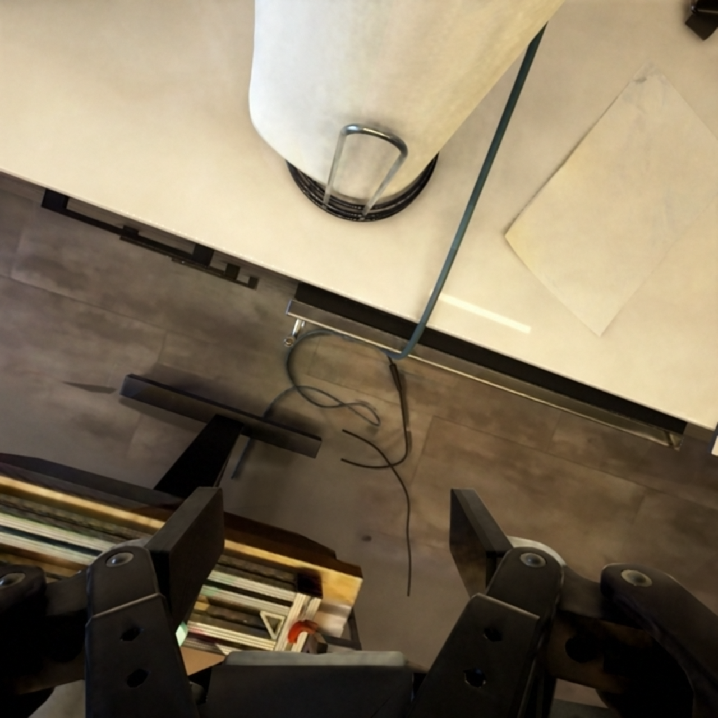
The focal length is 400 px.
Quick check: how far is the white paper sheet at x=652, y=159 from the cord at x=535, y=42 in centimeters? 24.9
Let me check the distance from the spot at pixel x=360, y=666 to the wire paper towel holder at x=348, y=215. I need it in centimeters. 41.3
What distance separates the spot at pixel x=381, y=227 from the spot at pixel x=332, y=319 in centimeters? 12.7
Who is nearer to the camera, the spot at pixel x=360, y=666 or the cord at x=535, y=42? spot at pixel x=360, y=666
Quick one: depth of the wire paper towel holder at x=348, y=215 in centimeters? 42.5
